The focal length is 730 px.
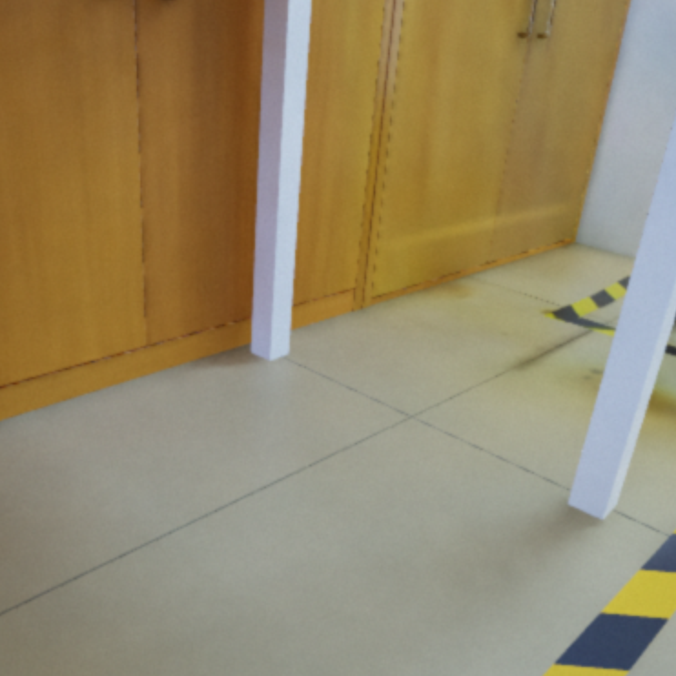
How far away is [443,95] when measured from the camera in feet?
4.117

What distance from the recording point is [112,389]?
3.014 feet

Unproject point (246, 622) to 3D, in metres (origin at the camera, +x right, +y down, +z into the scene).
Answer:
(-0.073, 0.228, 0.570)

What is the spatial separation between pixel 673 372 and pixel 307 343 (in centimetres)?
57.2

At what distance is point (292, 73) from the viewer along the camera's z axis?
0.905m

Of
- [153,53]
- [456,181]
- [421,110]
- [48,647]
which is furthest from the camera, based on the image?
[456,181]

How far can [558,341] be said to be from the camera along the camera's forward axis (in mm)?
1214

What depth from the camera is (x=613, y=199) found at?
1.794 metres

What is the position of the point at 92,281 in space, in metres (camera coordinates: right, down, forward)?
(-0.286, -0.065, 0.856)

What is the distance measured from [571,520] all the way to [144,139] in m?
0.630

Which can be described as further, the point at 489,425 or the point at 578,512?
the point at 489,425

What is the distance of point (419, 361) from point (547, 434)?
0.242 meters

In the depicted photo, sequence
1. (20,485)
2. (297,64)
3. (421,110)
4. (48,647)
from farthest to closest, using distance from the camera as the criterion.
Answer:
(421,110)
(297,64)
(20,485)
(48,647)

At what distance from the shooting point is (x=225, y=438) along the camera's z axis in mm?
832

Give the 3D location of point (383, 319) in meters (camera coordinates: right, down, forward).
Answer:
(0.077, -0.030, 1.235)

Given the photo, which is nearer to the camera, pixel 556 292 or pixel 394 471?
pixel 394 471

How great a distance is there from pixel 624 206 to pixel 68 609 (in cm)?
160.3

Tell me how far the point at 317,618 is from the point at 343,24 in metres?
0.796

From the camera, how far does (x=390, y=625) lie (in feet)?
1.903

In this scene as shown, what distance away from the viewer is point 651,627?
1.979 feet

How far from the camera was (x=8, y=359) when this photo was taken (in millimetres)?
806

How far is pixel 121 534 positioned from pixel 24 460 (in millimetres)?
170

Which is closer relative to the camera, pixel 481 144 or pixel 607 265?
pixel 481 144
